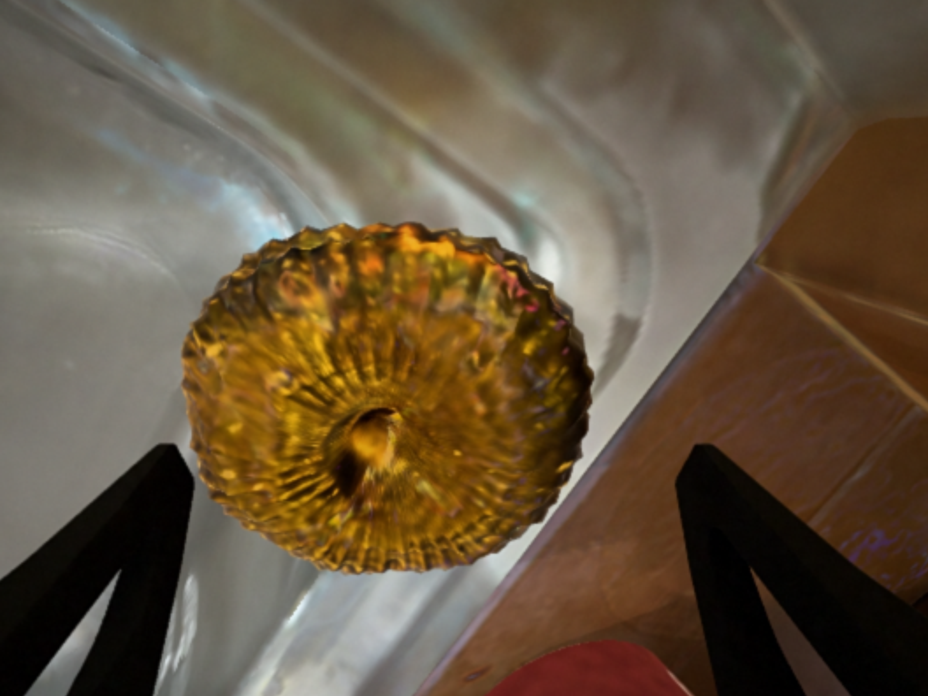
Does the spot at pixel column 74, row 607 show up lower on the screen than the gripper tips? Yes.
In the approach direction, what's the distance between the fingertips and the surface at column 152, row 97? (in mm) The surface at column 152, row 97: 161 mm.
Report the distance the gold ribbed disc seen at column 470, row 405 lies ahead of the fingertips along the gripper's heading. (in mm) 5 mm ahead.
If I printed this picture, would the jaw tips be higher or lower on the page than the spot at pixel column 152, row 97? In the picture, the jaw tips appear lower than the spot at pixel column 152, row 97.
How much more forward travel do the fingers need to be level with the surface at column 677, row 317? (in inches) 2.0 in in the pointing direction.
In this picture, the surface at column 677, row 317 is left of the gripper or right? Right, I think.
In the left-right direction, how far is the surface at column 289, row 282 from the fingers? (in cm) Probably 2.5 cm to the left.
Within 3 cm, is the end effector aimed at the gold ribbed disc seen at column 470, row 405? Yes
